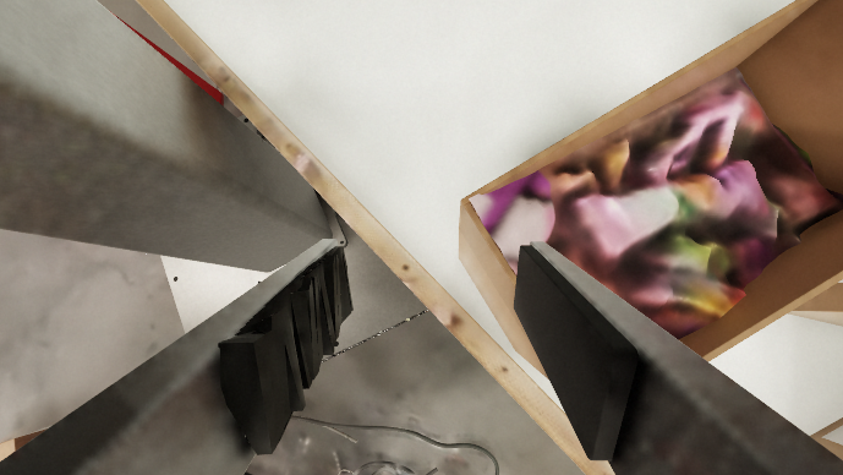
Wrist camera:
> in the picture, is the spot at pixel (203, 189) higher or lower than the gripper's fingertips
Higher
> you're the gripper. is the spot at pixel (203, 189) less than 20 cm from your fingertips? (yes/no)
No
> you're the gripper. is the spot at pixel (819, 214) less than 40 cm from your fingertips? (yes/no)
Yes
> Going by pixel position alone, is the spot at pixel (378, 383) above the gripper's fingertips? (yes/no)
No
